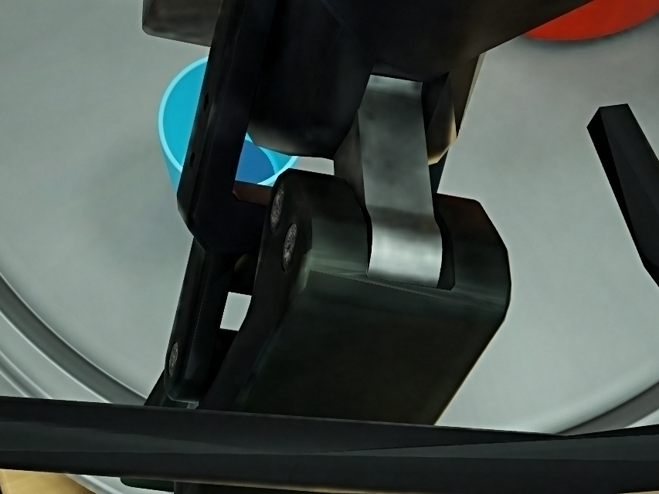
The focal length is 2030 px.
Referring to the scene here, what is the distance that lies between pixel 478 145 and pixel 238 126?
35.0cm

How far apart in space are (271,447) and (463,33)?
11.1 centimetres

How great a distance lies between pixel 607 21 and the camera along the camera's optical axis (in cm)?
62.4

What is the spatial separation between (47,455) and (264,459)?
0.016 m

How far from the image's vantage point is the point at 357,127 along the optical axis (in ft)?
0.845

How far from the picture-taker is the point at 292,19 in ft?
0.888

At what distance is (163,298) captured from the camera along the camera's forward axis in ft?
1.983

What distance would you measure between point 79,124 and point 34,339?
7.0cm

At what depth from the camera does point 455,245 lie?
0.247 m

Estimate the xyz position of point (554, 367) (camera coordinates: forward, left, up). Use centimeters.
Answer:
(60.6, -6.7, -3.6)

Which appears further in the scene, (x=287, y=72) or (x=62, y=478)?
(x=62, y=478)

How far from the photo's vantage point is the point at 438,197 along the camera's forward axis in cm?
25.9

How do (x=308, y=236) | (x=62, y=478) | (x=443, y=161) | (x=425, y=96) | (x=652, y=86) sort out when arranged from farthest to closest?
(x=652, y=86) → (x=62, y=478) → (x=443, y=161) → (x=425, y=96) → (x=308, y=236)

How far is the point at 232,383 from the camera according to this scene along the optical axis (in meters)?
0.262

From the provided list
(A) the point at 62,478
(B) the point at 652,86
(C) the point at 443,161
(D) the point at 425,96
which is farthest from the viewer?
(B) the point at 652,86

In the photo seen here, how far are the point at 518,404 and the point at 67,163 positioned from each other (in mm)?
154

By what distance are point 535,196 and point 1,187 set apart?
16.2 centimetres

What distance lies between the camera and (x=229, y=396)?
0.262 meters

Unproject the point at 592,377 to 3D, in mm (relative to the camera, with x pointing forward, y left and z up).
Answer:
(606, -78, -39)

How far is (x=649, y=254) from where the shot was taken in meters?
0.184

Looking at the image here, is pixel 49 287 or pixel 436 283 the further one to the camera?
pixel 49 287

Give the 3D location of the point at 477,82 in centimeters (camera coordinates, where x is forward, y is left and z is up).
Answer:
(63.1, -4.6, 5.1)
